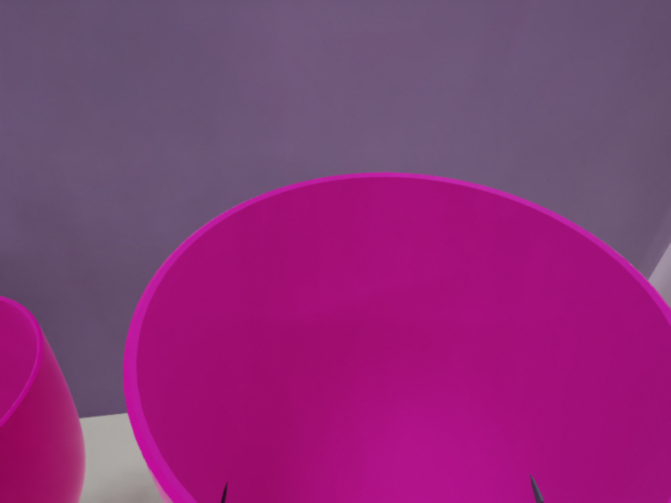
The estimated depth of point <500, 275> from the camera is 4.4 inches.
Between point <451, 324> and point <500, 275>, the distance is 0.8 inches.
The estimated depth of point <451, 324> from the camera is 5.0 inches.
